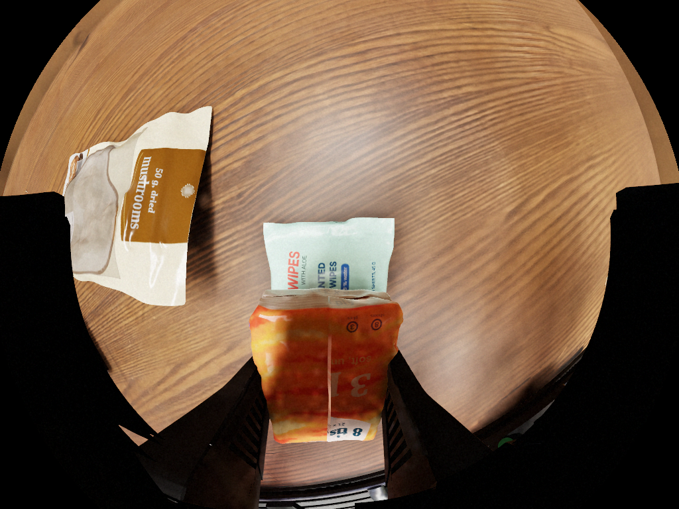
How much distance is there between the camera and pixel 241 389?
0.221 feet

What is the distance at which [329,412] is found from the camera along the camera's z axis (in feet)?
0.271

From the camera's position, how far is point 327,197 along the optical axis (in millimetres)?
147

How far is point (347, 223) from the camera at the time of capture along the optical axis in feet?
0.463

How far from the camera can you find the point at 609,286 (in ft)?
0.026

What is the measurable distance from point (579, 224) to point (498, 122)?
13.0 cm

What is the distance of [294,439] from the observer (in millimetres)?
88

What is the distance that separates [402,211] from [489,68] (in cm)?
15.3

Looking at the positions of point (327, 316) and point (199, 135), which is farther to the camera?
point (199, 135)

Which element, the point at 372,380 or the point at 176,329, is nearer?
the point at 372,380

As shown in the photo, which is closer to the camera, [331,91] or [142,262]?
[142,262]

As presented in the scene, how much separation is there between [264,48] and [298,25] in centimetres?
3.4

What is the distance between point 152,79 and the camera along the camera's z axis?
13.0cm

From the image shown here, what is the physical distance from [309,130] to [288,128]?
0.58 inches

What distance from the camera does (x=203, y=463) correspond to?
0.036 m

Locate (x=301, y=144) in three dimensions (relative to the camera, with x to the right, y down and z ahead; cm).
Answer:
(-2.4, -7.1, 14.2)

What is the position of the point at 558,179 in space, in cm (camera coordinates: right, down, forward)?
(19.2, -6.5, 14.2)
